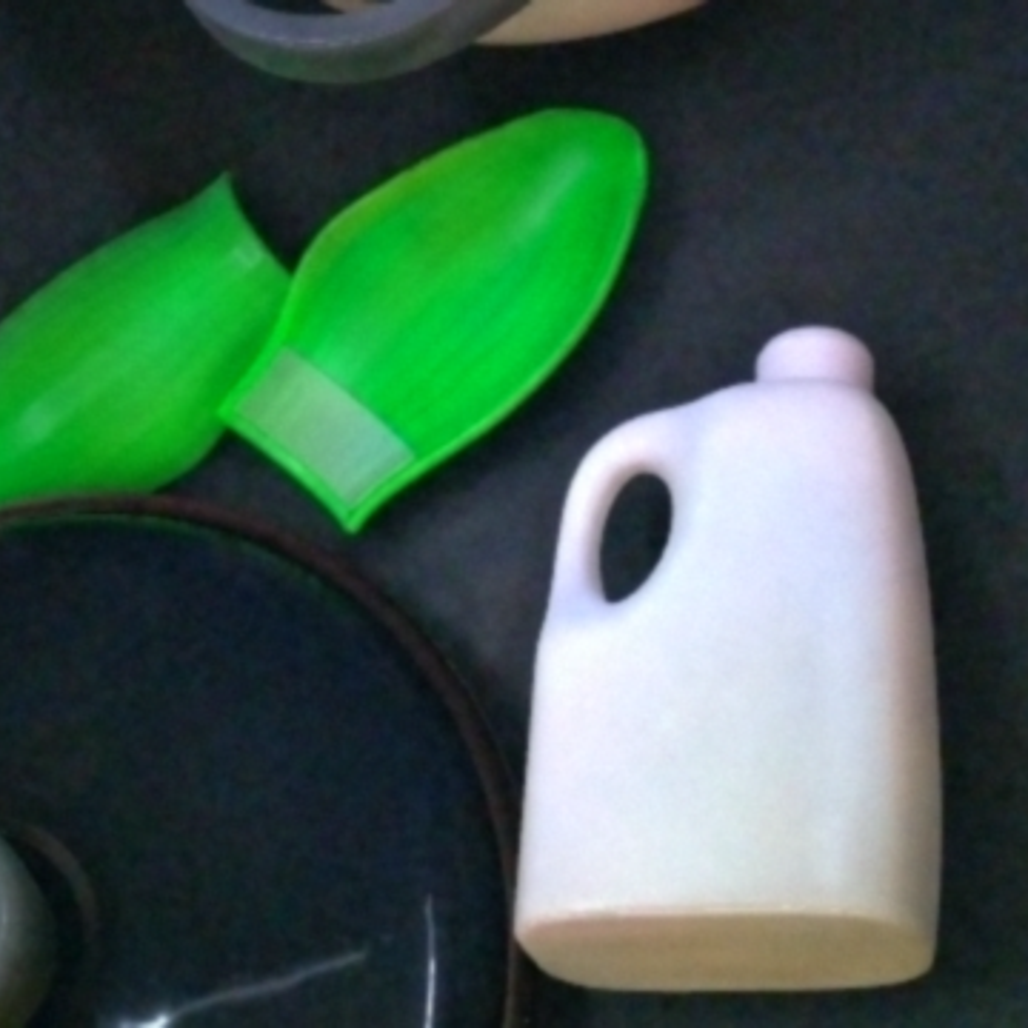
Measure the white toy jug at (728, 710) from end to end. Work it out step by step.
True span: about 6.2 cm
Edges: (728, 388), (728, 990)
Apparent span = 990 - 388 = 602 px
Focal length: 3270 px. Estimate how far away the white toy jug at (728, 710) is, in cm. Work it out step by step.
Depth = focal length * true span / apparent span = 3270 * 6.2 / 602 = 33.7 cm
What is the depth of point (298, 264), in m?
0.393
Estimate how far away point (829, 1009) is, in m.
0.336
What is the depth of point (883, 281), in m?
0.366
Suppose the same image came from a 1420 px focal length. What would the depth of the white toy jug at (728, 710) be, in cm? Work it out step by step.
Depth = focal length * true span / apparent span = 1420 * 6.2 / 602 = 14.6 cm
